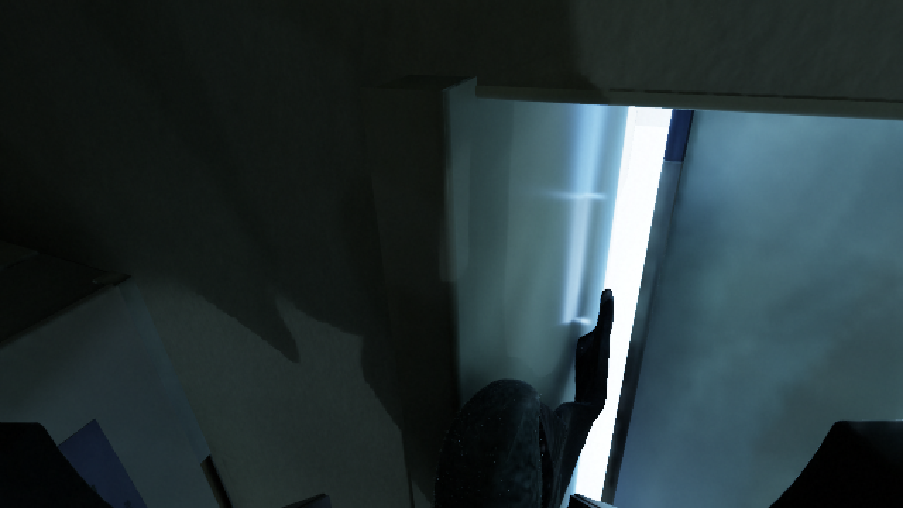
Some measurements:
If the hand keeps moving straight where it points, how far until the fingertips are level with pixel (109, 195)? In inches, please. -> Approx. 3.2 in.
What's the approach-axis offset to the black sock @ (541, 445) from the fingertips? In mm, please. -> 7 mm from the fingertips.
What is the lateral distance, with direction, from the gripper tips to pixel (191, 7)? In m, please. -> 0.071 m to the left to line up with pixel (191, 7).
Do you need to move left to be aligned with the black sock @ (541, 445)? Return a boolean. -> false
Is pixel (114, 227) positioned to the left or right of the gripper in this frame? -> From what I can see, left.
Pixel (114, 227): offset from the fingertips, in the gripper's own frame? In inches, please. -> Measured from the fingertips in the tool frame, pixel (114, 227) lies 5.6 in to the left, 2.4 in up and 3.3 in forward.
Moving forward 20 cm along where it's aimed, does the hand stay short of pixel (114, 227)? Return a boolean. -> false
